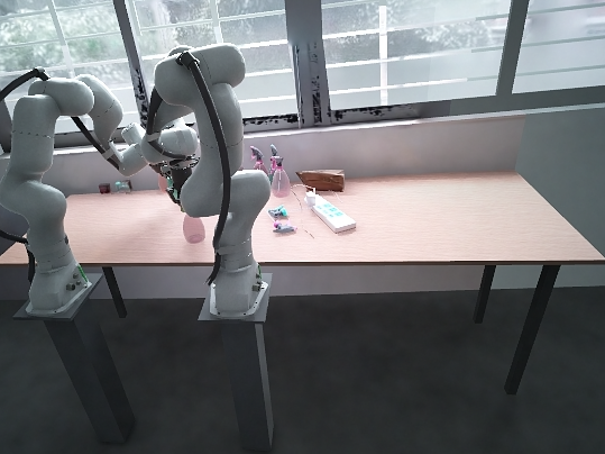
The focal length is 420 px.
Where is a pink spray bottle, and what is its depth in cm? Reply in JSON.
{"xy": [277, 182], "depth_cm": 185.8}
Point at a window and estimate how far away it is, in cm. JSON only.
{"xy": [312, 80], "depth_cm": 187.2}
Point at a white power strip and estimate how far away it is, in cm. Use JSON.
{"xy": [335, 221], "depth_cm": 161.7}
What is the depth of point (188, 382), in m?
1.986
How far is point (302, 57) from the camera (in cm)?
182.7
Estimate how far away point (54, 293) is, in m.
1.315
